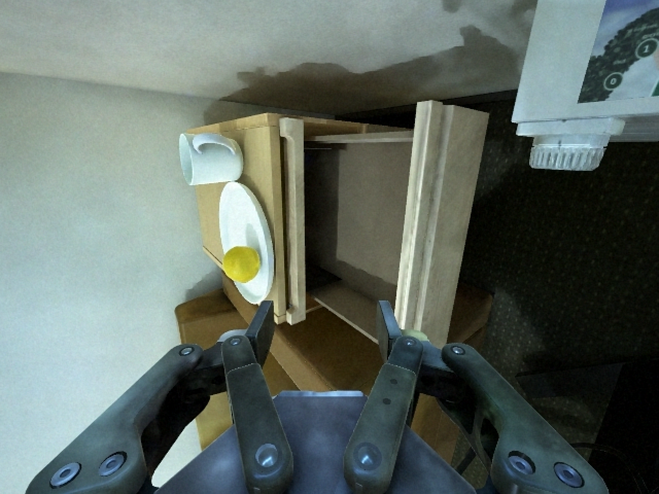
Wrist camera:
[request] I need to know which is nearer the camera, the white plate located at (239, 224) or the drawer located at (295, 144).
[reply] drawer
[request] What's the distance from my viewpoint to the white mug located at (214, 152)? [metres] Digits only.
[reply] 0.491
[request] The yellow lemon located at (245, 265) and point (46, 243): which of them is farther from the lens?
[reply] point (46, 243)
[request] How far away does point (640, 333) sit from the point where this was shot? [metres] Digits only.
[reply] 0.667
[request] how far apart the drawer located at (295, 144) and the white plate located at (239, 224)
[metres] Digits only.
[reply] 0.245
